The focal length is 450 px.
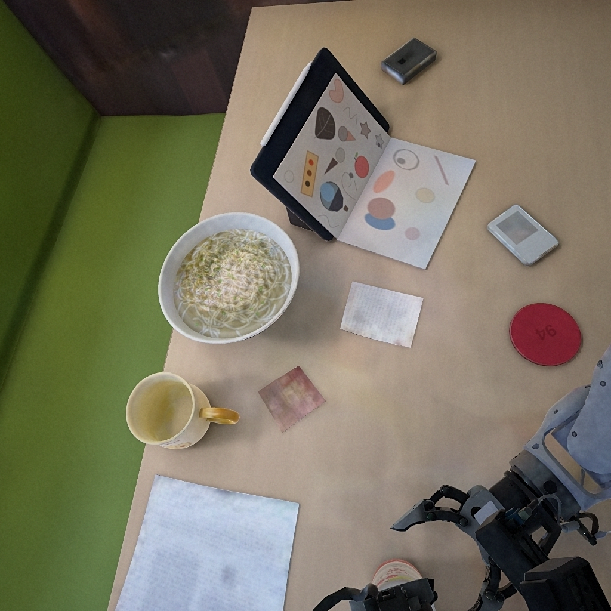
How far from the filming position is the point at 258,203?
2.614 feet

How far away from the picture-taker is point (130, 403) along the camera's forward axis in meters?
0.60

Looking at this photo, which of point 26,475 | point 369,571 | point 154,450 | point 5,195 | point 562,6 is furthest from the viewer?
point 5,195

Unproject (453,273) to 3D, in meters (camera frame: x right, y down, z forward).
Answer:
(0.225, -0.049, 0.691)

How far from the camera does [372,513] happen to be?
0.59 meters

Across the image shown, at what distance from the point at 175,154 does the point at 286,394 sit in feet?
2.84

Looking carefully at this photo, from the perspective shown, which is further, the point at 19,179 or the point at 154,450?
the point at 19,179

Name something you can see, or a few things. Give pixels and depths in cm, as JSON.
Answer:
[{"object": "white bowl", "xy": [249, 253], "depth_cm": 66.9}, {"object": "cream mug", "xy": [187, 416], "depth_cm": 66.9}, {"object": "white stylus", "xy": [301, 77], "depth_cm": 68.3}, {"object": "patterned booklet", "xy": [360, 203], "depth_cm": 76.0}, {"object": "red round coaster", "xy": [559, 344], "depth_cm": 62.4}, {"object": "black rectangular slab", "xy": [285, 130], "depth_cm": 67.5}]

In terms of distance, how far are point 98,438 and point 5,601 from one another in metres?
0.33

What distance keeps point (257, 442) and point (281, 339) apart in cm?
15.5

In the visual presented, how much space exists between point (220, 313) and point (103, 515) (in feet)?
1.88

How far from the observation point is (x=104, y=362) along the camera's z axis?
104.4 centimetres

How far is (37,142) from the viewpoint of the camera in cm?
113.3

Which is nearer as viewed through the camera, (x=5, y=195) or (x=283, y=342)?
(x=283, y=342)

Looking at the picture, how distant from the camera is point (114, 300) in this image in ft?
3.62

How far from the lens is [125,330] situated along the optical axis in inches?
41.97

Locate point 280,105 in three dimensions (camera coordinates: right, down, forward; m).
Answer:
(-0.049, -0.386, 0.875)

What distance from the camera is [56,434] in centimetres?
99.8
